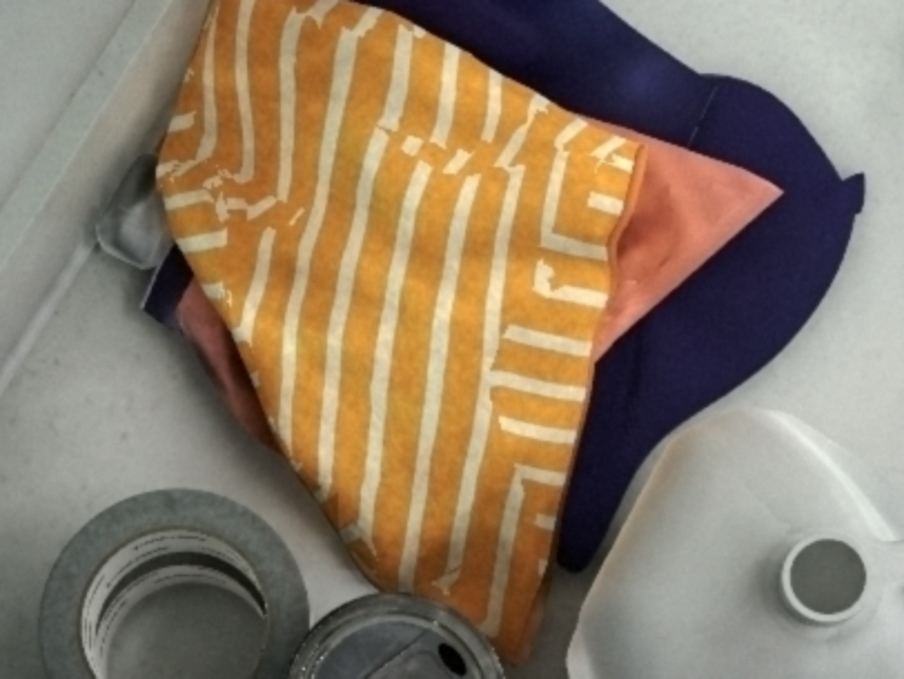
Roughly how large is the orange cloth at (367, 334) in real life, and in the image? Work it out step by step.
Actual size ≈ 20.8 cm
Endpoints: (314, 499), (460, 49)
Apparent size = √((460 − 314)² + (499 − 49)²) = 473 px
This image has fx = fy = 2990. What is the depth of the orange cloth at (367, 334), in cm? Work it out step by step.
Depth = focal length × actual size / apparent size = 2990 × 20.8 / 473 = 131.5 cm
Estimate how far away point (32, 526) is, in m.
1.35
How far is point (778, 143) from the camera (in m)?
1.38
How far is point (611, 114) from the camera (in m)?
1.36
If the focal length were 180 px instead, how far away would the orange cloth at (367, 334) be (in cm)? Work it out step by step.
Depth = focal length × actual size / apparent size = 180 × 20.8 / 473 = 7.9 cm
